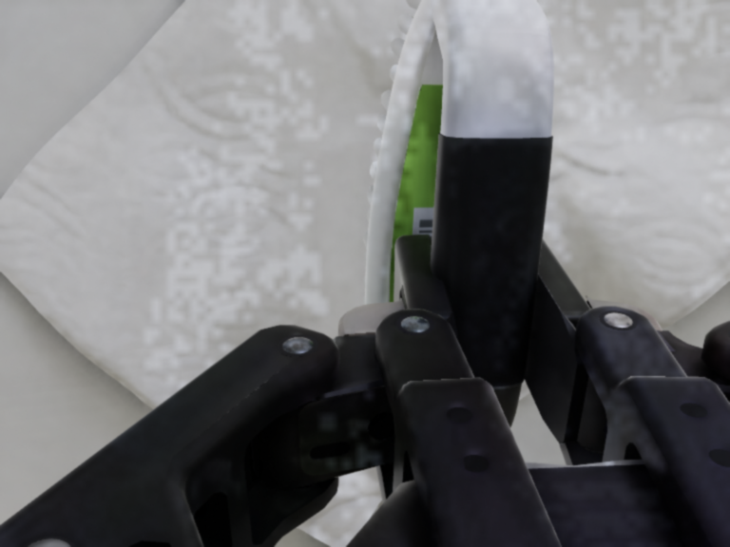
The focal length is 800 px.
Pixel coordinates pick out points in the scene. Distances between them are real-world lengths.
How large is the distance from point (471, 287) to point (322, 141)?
0.408 ft

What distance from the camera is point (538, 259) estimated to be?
5.67 inches

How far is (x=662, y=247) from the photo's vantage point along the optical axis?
0.837 feet

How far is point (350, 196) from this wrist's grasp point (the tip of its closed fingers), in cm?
10.0

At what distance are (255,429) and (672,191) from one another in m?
0.191

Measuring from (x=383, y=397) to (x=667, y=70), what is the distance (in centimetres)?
17.8

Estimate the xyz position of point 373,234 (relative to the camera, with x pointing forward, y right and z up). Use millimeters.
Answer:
(181, 2, 9)

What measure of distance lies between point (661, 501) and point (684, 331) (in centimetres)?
22.0

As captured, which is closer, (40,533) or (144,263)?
(40,533)

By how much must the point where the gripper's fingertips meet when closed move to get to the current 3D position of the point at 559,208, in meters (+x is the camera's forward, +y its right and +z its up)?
(0.089, 0.042, 0.022)

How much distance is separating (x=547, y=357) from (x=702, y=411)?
0.046 metres

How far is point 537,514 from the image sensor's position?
0.079 metres

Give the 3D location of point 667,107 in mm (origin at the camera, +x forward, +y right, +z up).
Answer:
(253, 96, 52)

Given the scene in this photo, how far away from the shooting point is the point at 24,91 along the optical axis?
24.6 centimetres

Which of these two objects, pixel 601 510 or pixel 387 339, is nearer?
pixel 601 510

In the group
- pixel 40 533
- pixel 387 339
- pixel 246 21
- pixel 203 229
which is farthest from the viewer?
pixel 203 229

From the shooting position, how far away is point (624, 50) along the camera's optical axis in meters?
0.246

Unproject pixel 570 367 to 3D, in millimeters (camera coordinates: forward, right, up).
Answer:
(128, 33, -15)

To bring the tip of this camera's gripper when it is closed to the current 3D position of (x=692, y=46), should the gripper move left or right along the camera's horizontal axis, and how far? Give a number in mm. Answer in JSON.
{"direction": "right", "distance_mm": 80}

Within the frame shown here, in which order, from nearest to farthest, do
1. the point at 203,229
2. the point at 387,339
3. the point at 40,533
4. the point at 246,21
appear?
the point at 40,533 < the point at 387,339 < the point at 246,21 < the point at 203,229

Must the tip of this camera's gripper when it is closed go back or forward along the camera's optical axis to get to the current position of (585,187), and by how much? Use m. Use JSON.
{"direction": "forward", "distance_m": 0.084}

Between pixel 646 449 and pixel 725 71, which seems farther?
pixel 725 71

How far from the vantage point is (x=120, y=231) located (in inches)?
10.12

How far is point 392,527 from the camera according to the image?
8.7 centimetres

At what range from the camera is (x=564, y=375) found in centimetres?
13.2

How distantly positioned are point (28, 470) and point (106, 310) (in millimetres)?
88

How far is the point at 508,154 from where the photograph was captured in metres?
0.135
